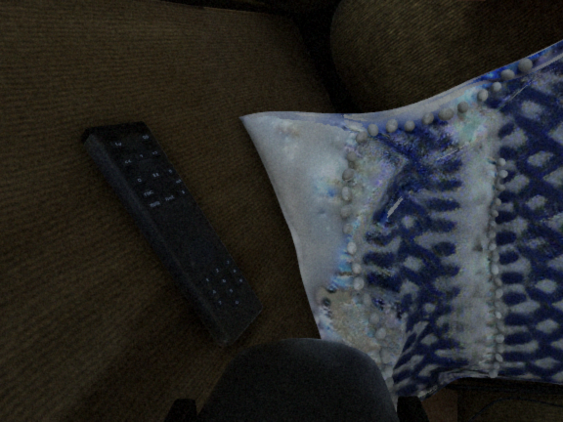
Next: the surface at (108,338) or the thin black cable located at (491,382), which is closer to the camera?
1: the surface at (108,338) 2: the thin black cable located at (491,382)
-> 1
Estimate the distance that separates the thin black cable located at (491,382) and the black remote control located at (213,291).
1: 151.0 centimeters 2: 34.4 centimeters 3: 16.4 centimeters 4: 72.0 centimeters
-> 2
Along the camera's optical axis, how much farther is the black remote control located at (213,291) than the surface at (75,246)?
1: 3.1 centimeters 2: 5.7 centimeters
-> 1
